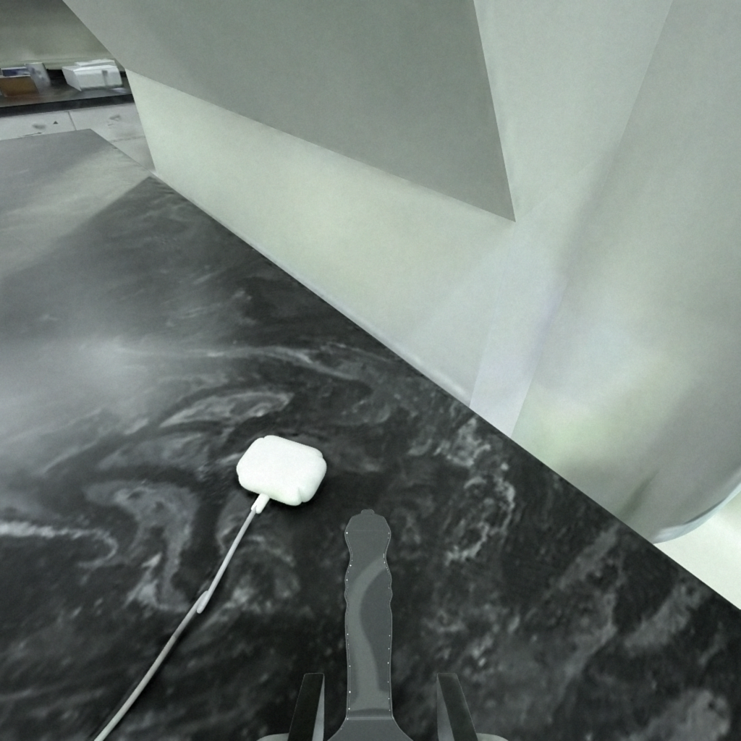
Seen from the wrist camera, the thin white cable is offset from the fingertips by 0.097 m left.
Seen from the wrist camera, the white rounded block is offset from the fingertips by 0.058 m left.
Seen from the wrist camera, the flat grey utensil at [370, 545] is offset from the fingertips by 0.004 m left.
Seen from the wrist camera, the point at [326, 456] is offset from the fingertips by 0.037 m left.
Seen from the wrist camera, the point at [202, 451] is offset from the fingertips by 0.133 m left.
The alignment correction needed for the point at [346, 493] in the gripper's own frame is 0.021 m left and 0.047 m up.
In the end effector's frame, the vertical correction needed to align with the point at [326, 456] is 0.070 m up.
